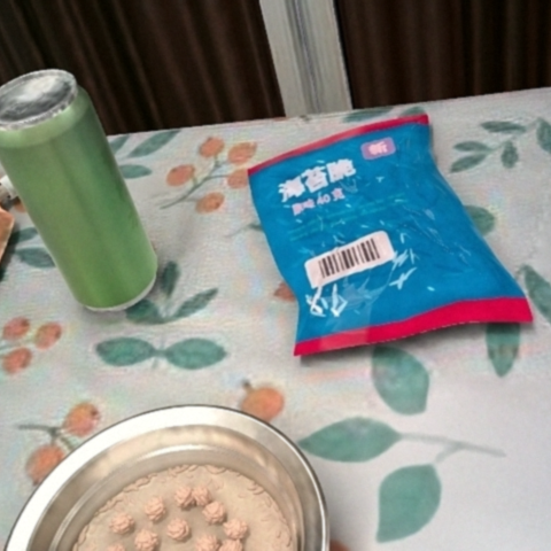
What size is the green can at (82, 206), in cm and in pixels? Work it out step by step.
True size ≈ 14.0 cm
Edge pixels: (18, 77), (132, 305)
Size in pixels = √((132 - 18)² + (305 - 77)²) = 255 px
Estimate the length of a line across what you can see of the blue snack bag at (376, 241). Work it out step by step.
True size ≈ 11.0 cm
Edge pixels: (277, 268), (470, 217)
Size in pixels = √((470 - 277)² + (268 - 217)²) = 200 px
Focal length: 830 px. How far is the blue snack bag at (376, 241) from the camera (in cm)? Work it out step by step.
Depth = focal length × true size / size in pixels = 830 × 11.0 / 200 = 45.6 cm
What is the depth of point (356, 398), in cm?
40.9
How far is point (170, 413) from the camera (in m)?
0.375
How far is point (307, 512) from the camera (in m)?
0.328
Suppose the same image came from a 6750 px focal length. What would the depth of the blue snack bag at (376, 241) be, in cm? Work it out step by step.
Depth = focal length × true size / size in pixels = 6750 × 11.0 / 200 = 371.2 cm
